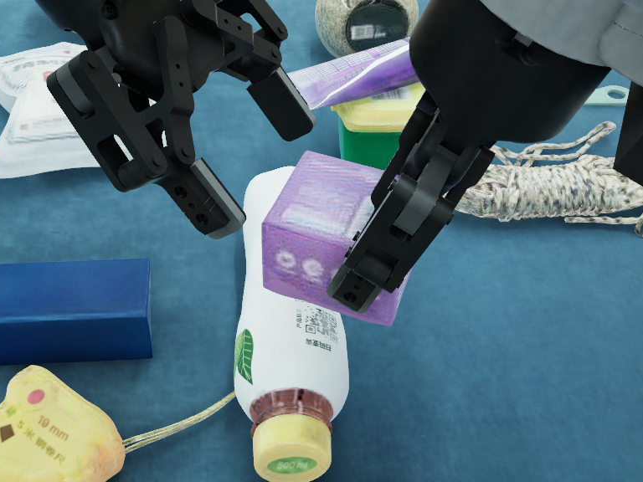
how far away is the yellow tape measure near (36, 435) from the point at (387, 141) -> 32.6 centimetres
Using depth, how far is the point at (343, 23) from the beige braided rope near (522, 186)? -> 24.7 centimetres
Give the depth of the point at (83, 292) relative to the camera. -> 52.9 centimetres
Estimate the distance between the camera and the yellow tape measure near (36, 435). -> 45.0 centimetres
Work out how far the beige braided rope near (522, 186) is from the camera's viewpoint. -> 64.2 centimetres
